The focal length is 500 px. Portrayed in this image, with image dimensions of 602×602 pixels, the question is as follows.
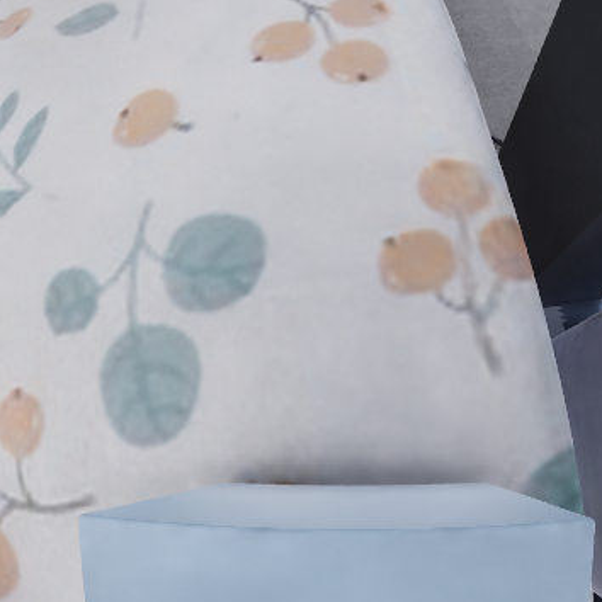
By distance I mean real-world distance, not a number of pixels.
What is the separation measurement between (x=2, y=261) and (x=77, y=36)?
103mm

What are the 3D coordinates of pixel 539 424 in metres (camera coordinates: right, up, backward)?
(0.062, -0.032, -0.118)

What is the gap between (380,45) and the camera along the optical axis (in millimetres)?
156

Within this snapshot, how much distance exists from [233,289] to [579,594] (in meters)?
0.11

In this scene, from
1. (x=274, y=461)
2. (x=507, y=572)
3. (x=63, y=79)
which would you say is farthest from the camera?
(x=63, y=79)

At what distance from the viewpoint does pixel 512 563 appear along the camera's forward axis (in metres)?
0.05

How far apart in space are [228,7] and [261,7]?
0.045 ft

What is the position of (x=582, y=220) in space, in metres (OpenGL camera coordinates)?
(0.194, 0.062, -0.311)

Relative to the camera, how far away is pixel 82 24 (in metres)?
0.19

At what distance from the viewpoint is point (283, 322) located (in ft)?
0.44

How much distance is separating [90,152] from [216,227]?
6.2cm

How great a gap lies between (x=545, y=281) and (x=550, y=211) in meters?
0.09

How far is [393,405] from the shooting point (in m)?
0.12

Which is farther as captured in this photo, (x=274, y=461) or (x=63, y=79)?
(x=63, y=79)

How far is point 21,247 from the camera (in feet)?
0.52

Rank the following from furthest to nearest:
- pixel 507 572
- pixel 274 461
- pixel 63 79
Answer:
pixel 63 79 > pixel 274 461 > pixel 507 572

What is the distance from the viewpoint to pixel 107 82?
17.3 centimetres

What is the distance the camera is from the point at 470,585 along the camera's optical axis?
0.05 metres

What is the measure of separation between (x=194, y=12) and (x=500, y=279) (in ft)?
0.51

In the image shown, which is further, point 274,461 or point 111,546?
point 274,461

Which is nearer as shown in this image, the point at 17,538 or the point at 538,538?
the point at 538,538

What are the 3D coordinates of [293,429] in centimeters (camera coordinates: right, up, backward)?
(-0.2, -3.3, -12.5)

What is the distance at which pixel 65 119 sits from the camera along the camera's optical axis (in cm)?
17.2
